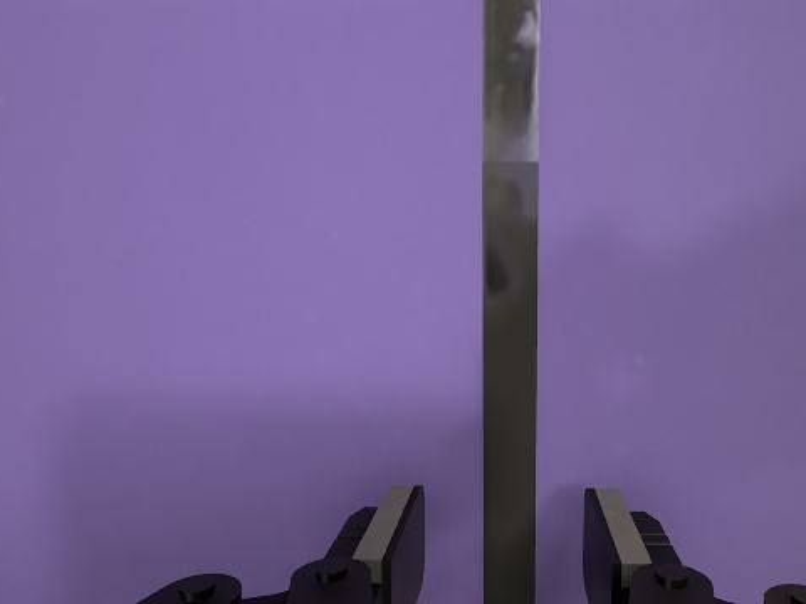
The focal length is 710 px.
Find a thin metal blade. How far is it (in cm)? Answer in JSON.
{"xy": [518, 151], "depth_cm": 15.5}
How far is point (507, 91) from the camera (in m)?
0.153
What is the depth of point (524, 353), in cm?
16.1
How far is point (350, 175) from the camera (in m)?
0.156
